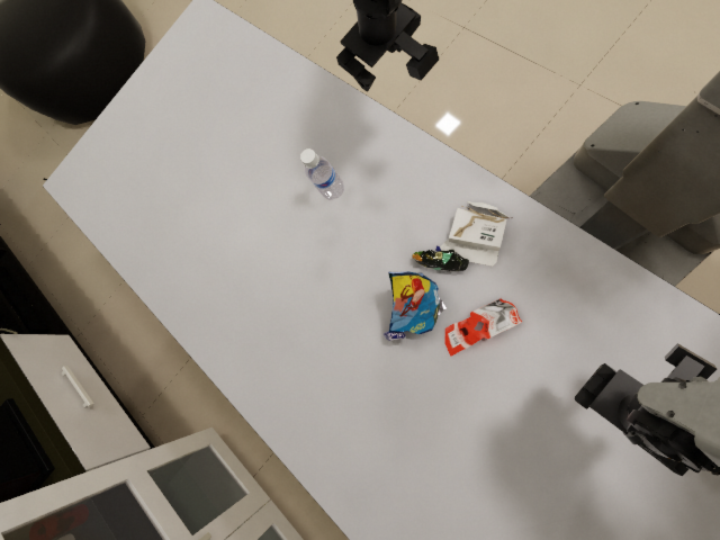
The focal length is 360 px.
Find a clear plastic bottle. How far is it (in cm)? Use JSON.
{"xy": [326, 174], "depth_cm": 74.8}
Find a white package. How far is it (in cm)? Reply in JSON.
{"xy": [465, 235], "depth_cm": 73.5}
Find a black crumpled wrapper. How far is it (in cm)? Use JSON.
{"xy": [442, 261], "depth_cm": 73.5}
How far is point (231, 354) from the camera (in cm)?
84.7
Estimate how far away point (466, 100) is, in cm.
163.7
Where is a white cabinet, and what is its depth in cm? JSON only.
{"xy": [60, 369], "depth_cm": 129.5}
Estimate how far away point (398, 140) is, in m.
0.846
